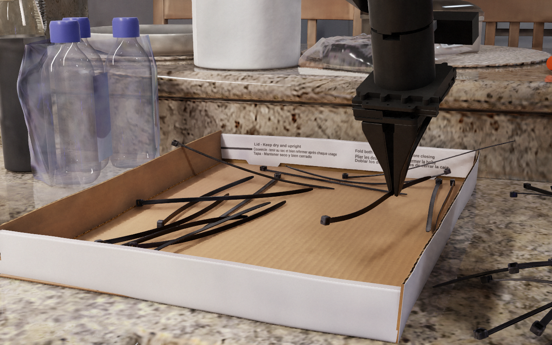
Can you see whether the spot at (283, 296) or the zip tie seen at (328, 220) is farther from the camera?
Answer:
zip tie seen at (328, 220)
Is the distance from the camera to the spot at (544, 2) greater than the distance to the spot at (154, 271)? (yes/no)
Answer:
yes
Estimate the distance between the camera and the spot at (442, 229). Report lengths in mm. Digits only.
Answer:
573
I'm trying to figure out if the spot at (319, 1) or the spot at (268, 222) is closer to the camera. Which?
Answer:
spot at (268, 222)
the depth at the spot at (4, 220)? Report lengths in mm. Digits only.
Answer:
712
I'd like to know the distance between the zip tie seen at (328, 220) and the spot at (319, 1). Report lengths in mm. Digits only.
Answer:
976
